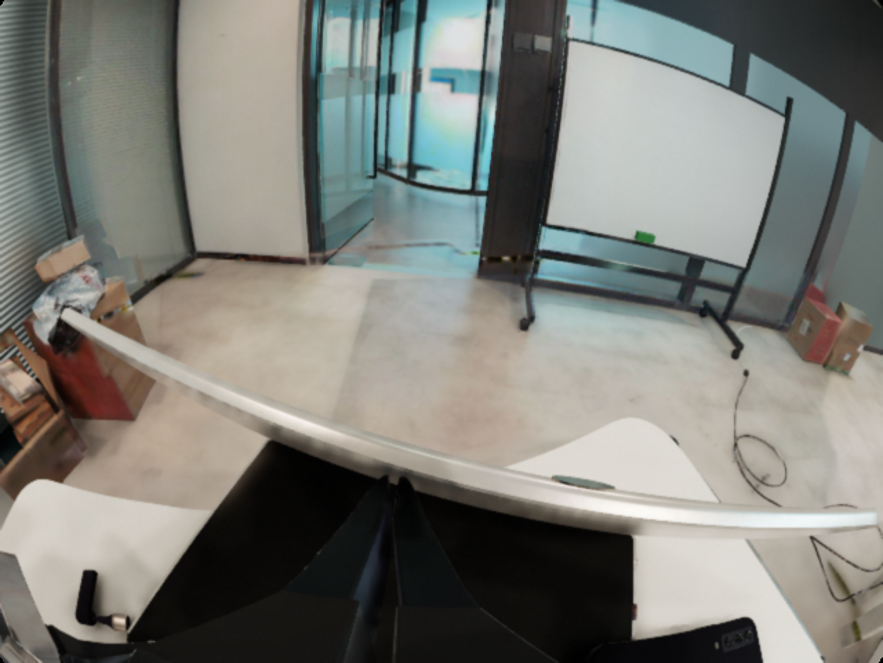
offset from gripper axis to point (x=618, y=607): Right: 13.8 centimetres; down: 17.2 centimetres.
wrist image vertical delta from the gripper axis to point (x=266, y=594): Down: 15.6 centimetres.
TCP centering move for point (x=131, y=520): Left: 25.4 centimetres; down: 15.5 centimetres.
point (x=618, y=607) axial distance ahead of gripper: 2.9 centimetres.
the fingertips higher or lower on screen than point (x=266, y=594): Higher.
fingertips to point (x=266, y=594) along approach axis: 3.8 centimetres.
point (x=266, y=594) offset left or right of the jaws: Left: 10.2 centimetres.
